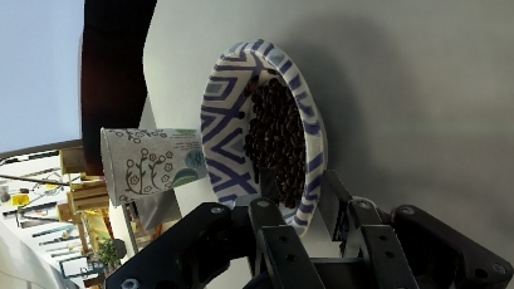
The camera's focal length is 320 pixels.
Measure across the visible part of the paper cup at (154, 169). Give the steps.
Real span ≈ 7.0 cm
Opposite edges: (147, 128), (159, 192)
Apparent span = √((159 − 147)² + (192 − 128)²) = 65 px
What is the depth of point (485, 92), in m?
0.114
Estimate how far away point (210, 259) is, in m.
0.119
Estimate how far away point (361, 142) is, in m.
0.180
